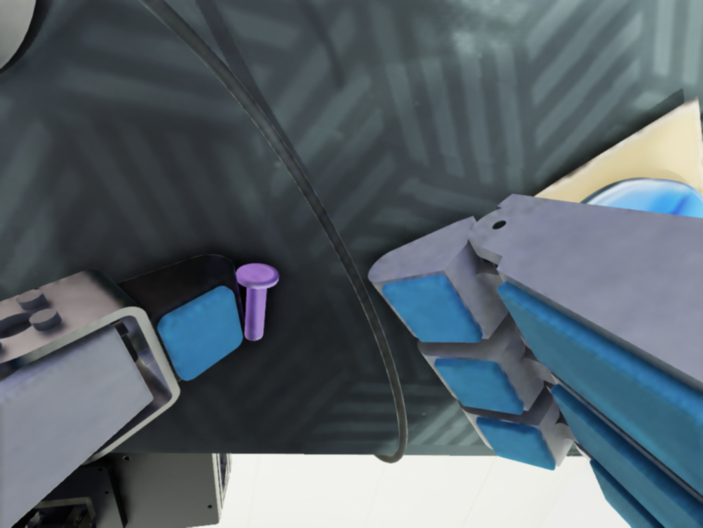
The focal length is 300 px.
Find the real distance, not the image one, between the point at 231,185 and the purple peg at 254,283. Tell me briefly. Answer: Somewhere around 2.9 cm.
Find the real distance, not the image one, between the point at 75,471 and the point at 436,86. Tell me briefly. Answer: Somewhere around 79.8 cm.
Find the real distance, not the image one, between the point at 110,160 and the point at 197,111. Tell me briefly. Answer: Somewhere around 2.7 cm.
